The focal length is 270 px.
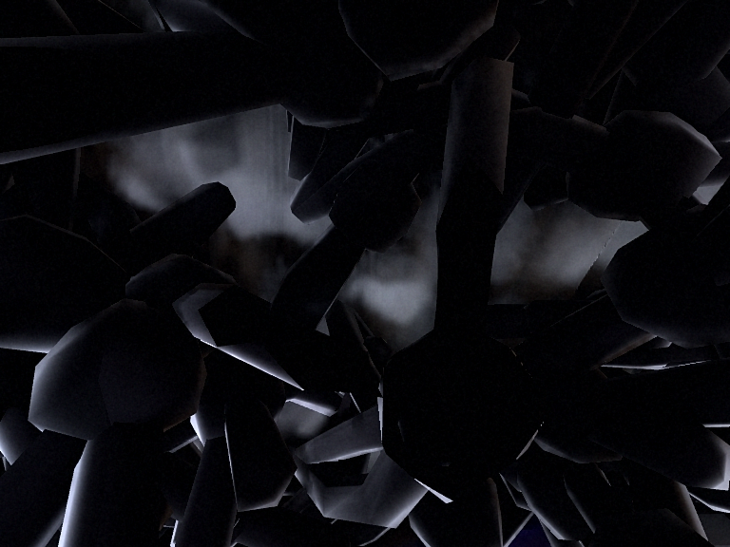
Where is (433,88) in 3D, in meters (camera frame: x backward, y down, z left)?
(-0.023, -0.015, -0.006)

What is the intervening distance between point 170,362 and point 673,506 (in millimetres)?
35

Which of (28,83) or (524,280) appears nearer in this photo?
(28,83)

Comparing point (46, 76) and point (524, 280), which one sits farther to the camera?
point (524, 280)

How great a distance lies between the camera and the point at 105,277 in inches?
0.74

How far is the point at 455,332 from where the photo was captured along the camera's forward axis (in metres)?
0.018

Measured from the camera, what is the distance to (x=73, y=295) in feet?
0.056

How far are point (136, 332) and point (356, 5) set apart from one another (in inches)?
0.83

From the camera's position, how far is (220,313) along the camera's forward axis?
19 millimetres

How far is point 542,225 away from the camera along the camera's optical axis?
0.034m

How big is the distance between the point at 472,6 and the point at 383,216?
1.4cm

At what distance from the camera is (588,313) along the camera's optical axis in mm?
23

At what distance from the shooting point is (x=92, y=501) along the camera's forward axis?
0.012 m

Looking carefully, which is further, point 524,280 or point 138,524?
point 524,280

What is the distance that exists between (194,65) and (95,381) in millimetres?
16

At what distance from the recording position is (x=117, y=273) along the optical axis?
0.020 metres

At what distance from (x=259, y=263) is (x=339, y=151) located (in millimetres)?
15

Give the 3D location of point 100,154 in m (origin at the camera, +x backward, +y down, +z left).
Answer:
(-0.027, -0.012, 0.026)

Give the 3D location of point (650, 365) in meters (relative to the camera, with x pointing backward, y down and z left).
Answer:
(-0.038, 0.013, -0.040)

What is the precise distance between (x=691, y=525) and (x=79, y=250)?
4.5cm

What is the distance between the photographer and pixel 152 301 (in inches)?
0.73
